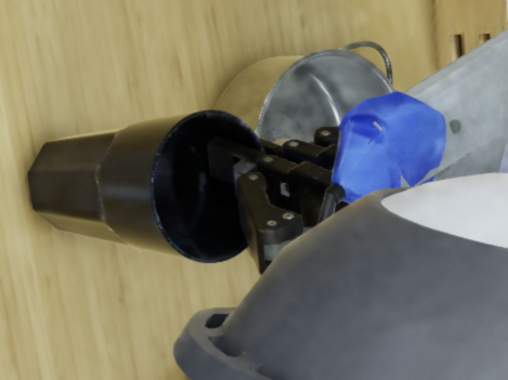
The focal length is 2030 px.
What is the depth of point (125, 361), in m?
1.156
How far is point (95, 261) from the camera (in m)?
1.142
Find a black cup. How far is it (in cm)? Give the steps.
Position in the image: (137, 181)
Edge pixels: (130, 245), (154, 118)
Size in the image = √((154 - 130)² + (245 - 118)²) = 129 px
Real size ≈ 6.7 cm
Depth = focal length · real size / size in the image = 2030 · 6.7 / 129 = 105.4 cm
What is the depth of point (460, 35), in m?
1.274
